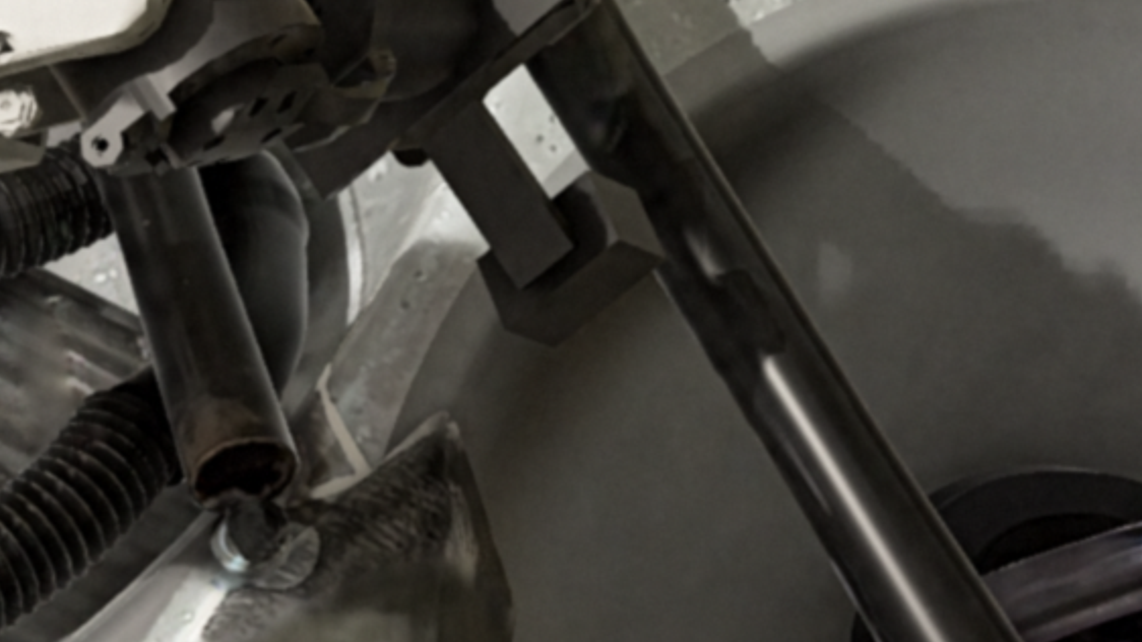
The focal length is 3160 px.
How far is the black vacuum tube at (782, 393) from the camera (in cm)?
89.1
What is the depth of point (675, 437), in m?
1.14
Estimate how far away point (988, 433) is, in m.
1.19
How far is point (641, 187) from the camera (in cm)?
91.9
